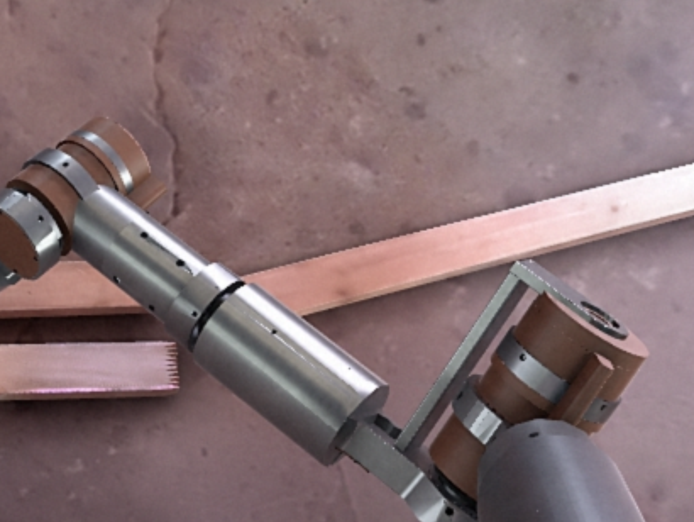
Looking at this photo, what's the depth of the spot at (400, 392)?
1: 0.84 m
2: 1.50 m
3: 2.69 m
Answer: 2: 1.50 m
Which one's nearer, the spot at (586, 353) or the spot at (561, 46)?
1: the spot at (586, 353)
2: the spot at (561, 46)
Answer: 1: the spot at (586, 353)
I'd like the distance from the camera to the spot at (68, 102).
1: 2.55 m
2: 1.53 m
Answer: 2: 1.53 m
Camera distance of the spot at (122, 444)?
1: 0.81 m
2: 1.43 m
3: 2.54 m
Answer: 2: 1.43 m
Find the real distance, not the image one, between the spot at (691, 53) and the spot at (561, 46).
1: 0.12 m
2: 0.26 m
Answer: 1: 0.12 m
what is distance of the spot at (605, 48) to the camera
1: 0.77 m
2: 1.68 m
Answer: 2: 1.68 m
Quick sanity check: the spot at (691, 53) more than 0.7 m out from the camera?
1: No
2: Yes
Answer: 2: Yes
